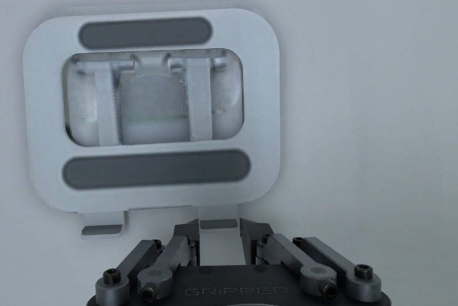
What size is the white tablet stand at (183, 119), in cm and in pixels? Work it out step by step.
Actual size ≈ 15.2 cm
Endpoints: (26, 125), (280, 116)
Apparent size = sqrt((280 - 26)^2 + (125 - 116)^2) = 254 px
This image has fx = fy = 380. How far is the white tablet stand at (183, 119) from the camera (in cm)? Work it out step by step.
Depth = focal length * actual size / apparent size = 380 * 15.2 / 254 = 22.7 cm
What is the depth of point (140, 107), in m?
0.236
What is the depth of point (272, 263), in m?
0.152
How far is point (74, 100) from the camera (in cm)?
23.7
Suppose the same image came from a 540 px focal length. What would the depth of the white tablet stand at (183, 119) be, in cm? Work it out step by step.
Depth = focal length * actual size / apparent size = 540 * 15.2 / 254 = 32.3 cm
